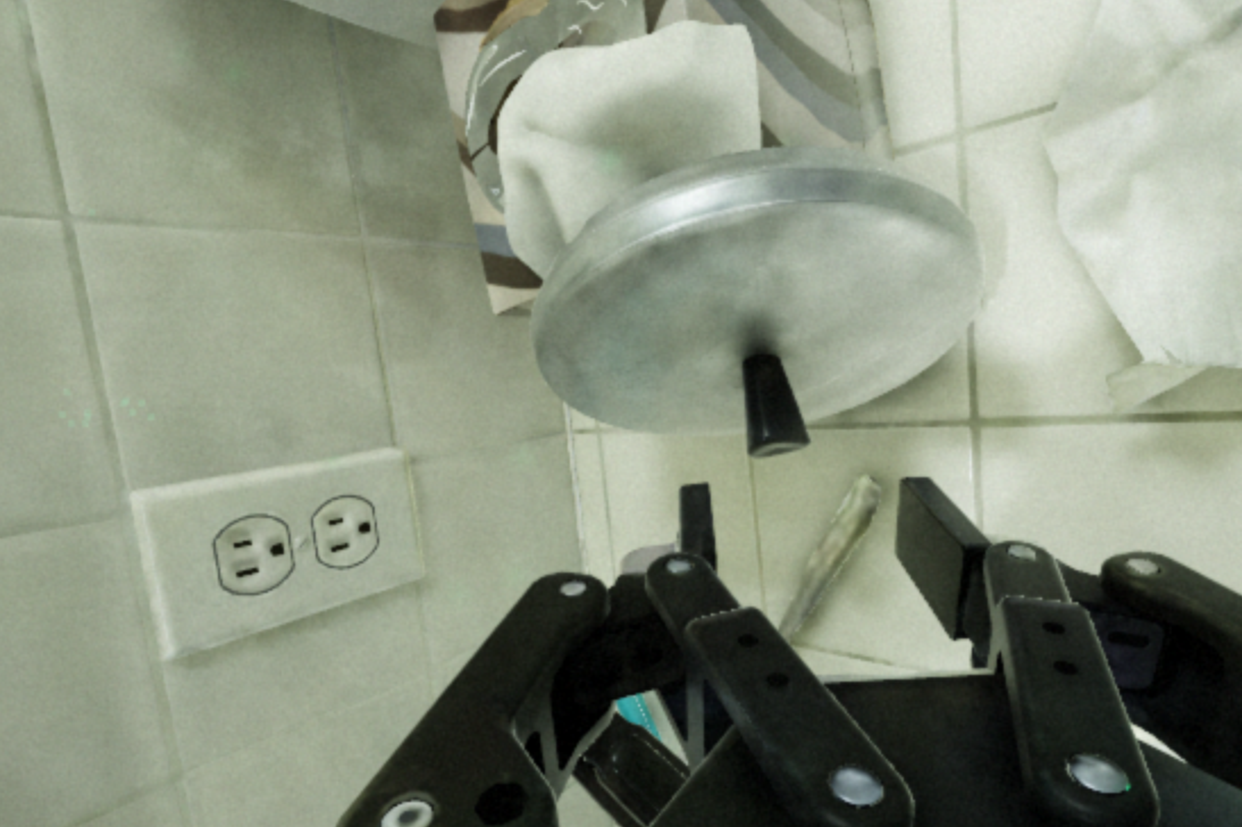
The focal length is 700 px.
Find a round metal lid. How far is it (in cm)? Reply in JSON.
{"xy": [754, 341], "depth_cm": 23.0}
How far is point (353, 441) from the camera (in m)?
0.337
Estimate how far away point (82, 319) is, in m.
0.260
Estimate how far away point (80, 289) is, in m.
0.260
